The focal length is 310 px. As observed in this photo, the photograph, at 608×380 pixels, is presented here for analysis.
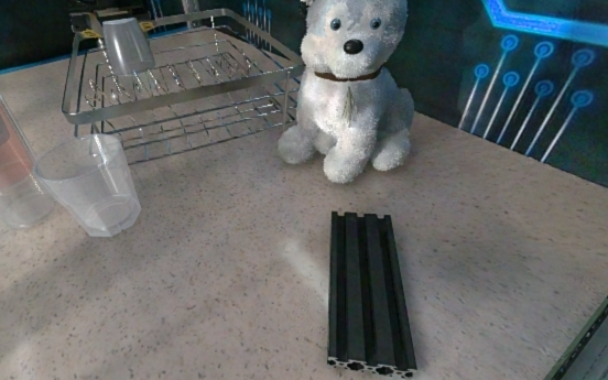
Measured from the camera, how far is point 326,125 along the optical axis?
0.372m

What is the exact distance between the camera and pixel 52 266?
29.5cm

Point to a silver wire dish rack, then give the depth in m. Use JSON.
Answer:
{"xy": [278, 76], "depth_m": 0.394}

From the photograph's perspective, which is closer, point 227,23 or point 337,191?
point 337,191

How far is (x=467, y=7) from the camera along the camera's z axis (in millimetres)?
432

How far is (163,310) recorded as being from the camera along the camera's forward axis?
0.266 m

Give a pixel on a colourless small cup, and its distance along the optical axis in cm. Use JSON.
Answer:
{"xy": [109, 197], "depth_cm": 29.8}

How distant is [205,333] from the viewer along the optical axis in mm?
254

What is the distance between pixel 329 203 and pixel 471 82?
0.274m

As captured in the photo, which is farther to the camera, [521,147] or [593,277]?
[521,147]

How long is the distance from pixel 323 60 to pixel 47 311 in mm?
355

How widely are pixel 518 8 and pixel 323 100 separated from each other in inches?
9.94

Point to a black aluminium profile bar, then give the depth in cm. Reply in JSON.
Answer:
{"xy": [361, 284], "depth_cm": 27.4}

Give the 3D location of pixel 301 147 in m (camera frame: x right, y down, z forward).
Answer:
(-0.007, -0.056, 0.407)

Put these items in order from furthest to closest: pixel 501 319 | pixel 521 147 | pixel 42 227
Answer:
pixel 521 147, pixel 42 227, pixel 501 319

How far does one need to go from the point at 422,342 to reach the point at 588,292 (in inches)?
6.17

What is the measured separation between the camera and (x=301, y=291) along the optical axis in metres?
0.287

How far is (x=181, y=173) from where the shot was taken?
16.30 inches

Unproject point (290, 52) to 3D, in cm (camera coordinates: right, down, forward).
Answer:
(-2.3, -19.8, 45.0)

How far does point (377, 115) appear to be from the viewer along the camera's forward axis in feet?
1.163
